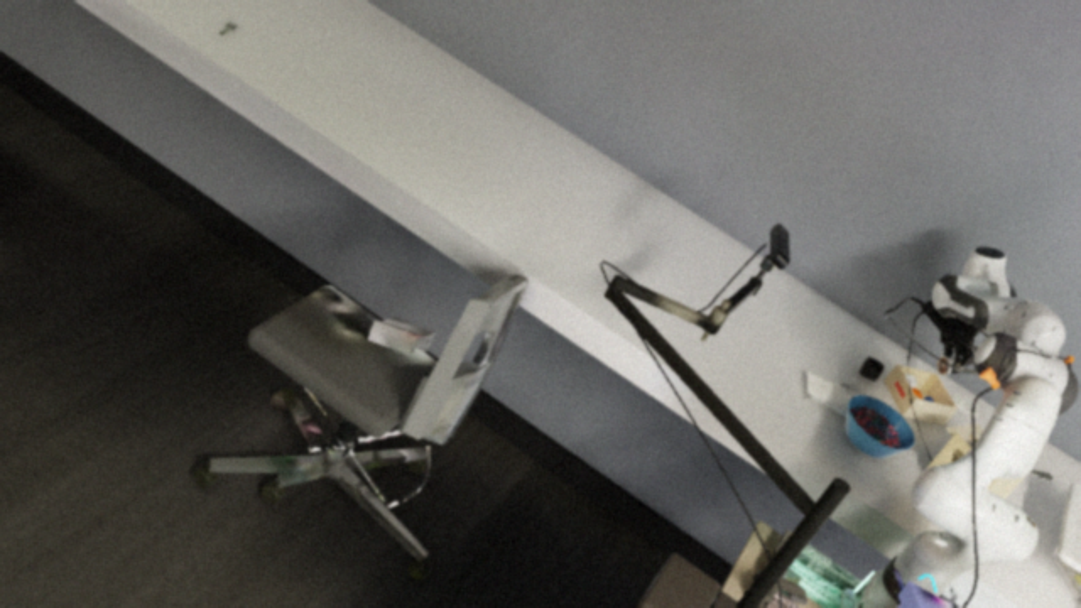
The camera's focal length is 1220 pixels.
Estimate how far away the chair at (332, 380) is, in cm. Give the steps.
Actual span: about 52.1 cm
Opposite edges: (263, 357), (459, 424)
Span in pixels = sqrt((459 - 263)^2 + (424 - 357)^2) = 207 px
Depth = focal length * actual span / span in pixels = 1220 * 52.1 / 207 = 307.1 cm
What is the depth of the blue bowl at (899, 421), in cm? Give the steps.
Actual span: about 17.2 cm
Opposite edges: (849, 401), (900, 452)
Span in pixels = sqrt((900 - 849)^2 + (452 - 401)^2) = 72 px
Depth = focal length * actual span / span in pixels = 1220 * 17.2 / 72 = 291.4 cm
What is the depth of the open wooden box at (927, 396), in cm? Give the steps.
Actual span: about 17.4 cm
Opposite edges: (887, 386), (955, 404)
Span in pixels = sqrt((955 - 887)^2 + (404 - 386)^2) = 70 px
Depth = focal length * actual span / span in pixels = 1220 * 17.4 / 70 = 303.3 cm
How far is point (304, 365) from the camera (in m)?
2.855
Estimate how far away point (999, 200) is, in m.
3.095
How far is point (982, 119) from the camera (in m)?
3.039
